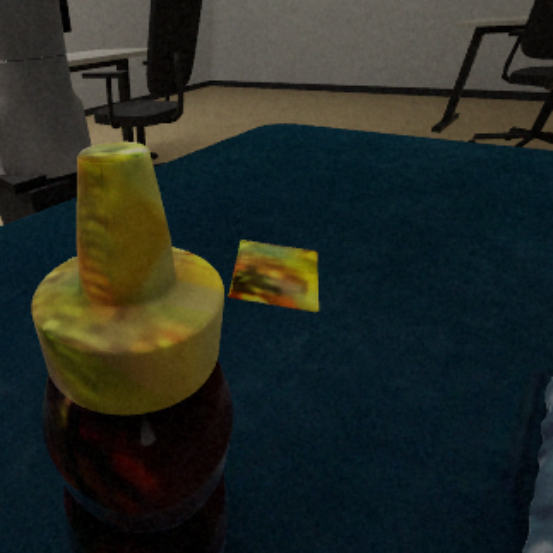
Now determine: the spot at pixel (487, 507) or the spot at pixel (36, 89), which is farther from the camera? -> The spot at pixel (36, 89).
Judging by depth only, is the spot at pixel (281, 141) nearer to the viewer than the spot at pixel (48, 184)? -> No.
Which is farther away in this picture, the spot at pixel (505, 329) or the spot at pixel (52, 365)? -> The spot at pixel (505, 329).
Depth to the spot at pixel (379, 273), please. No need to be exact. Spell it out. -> Thirty-five centimetres.
